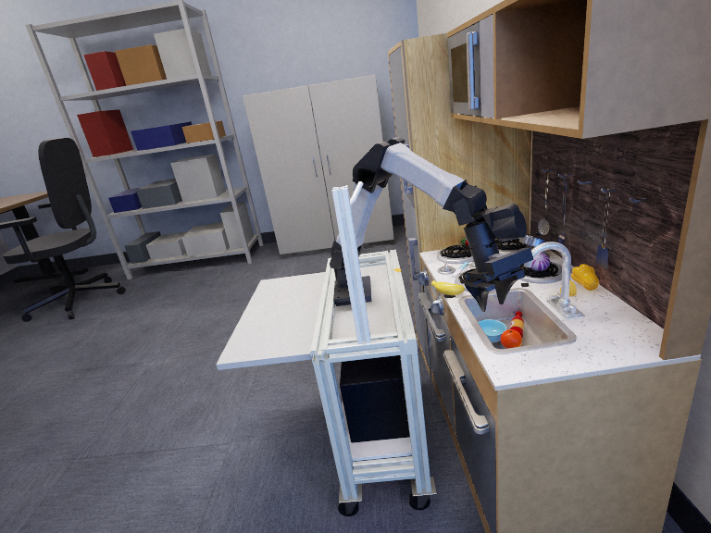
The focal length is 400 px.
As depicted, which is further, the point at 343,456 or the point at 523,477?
the point at 343,456

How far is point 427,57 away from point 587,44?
711 millimetres

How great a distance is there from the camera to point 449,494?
3.846 ft

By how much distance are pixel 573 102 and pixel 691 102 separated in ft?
1.107

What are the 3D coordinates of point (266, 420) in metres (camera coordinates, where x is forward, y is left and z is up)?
(1.559, 0.345, -0.595)

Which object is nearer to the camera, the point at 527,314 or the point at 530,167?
the point at 527,314

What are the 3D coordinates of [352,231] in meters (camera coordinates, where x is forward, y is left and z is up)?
(0.813, 0.007, 0.070)

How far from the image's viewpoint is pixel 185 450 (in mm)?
1478

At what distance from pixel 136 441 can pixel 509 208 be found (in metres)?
1.582

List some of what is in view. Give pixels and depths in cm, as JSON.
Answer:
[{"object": "dark grey door", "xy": [482, 462], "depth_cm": 97.0}, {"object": "oven door", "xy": [442, 330], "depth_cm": 119.8}, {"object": "freezer door", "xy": [397, 80], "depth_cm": 133.5}, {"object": "microwave door", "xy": [469, 96], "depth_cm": 98.3}, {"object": "tap spout", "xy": [565, 273], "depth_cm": 91.8}]

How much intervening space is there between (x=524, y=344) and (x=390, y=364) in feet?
1.160

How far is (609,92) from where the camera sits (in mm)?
569

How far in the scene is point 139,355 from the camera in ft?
7.019

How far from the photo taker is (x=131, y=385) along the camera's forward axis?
1.901 metres

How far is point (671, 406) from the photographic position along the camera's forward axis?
2.632 ft

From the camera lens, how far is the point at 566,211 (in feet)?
3.772

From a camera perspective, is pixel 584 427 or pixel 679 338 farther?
pixel 584 427

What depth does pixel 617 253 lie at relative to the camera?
954 mm
